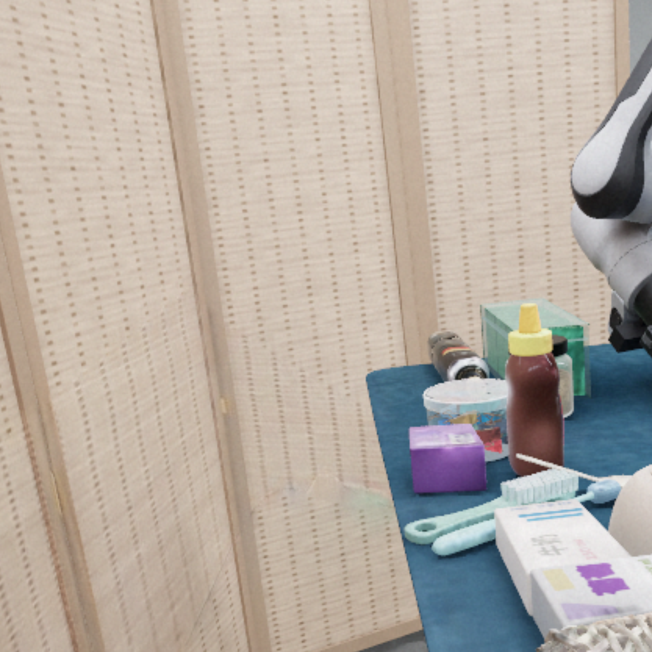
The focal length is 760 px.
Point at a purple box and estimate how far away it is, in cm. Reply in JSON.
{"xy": [438, 458], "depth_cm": 71.9}
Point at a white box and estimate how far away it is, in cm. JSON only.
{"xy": [568, 538], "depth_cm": 53.9}
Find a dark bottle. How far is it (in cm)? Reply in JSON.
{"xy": [454, 349], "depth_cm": 109.6}
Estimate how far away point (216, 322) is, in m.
1.444
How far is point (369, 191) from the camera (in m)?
1.516
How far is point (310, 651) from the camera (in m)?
1.667
